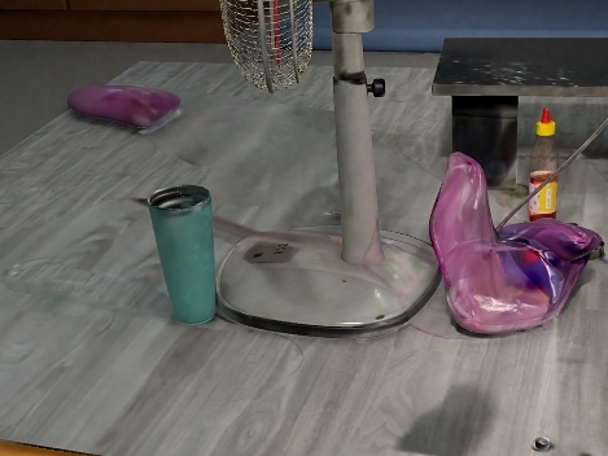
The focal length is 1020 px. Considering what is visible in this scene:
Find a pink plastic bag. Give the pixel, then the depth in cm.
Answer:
(491, 292), 142.2 cm

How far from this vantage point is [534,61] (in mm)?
1881

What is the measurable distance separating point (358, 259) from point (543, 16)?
1.58 metres

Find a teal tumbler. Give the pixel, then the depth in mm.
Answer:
(184, 228), 1464 mm

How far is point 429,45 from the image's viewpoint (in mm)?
2820

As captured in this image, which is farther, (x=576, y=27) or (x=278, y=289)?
(x=576, y=27)

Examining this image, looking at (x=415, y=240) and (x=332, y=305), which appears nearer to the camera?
(x=332, y=305)

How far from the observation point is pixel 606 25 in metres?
2.74

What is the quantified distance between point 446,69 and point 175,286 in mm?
687

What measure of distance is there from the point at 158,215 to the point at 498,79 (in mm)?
689

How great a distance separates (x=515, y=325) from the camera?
143.9cm

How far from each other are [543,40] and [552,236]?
0.67m

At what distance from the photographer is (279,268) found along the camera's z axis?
1.59m

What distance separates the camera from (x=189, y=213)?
1.46 metres

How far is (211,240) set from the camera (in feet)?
4.95

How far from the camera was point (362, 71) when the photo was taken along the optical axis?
145.8cm

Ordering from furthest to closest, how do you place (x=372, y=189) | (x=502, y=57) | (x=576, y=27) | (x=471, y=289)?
1. (x=576, y=27)
2. (x=502, y=57)
3. (x=372, y=189)
4. (x=471, y=289)

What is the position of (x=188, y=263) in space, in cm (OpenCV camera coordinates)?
(-16.8, 5.2, 149.1)

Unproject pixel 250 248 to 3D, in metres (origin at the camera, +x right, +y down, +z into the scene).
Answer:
(-0.088, 0.033, 1.694)
